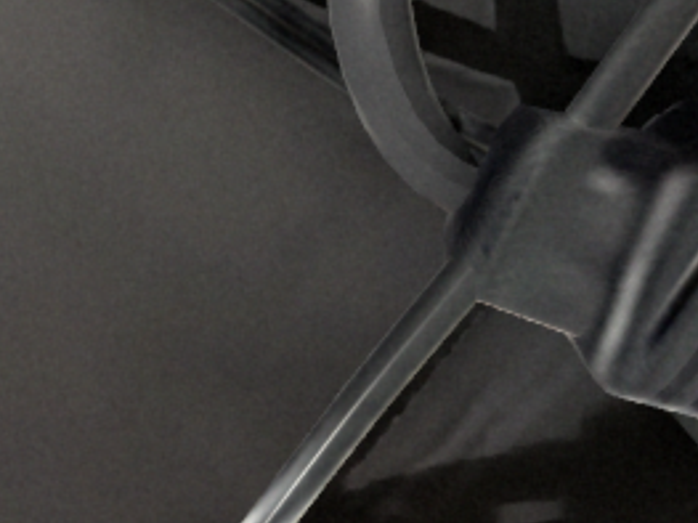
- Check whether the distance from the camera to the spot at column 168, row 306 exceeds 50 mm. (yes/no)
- yes
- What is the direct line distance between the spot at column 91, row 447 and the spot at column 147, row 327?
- 26 mm
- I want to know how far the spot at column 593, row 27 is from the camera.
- 93 mm
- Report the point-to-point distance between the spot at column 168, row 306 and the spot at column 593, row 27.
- 65 mm
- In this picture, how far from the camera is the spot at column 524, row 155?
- 59 mm
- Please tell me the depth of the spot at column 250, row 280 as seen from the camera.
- 105 mm
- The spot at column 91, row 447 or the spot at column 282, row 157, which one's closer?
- the spot at column 282, row 157
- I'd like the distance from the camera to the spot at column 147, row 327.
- 107 mm
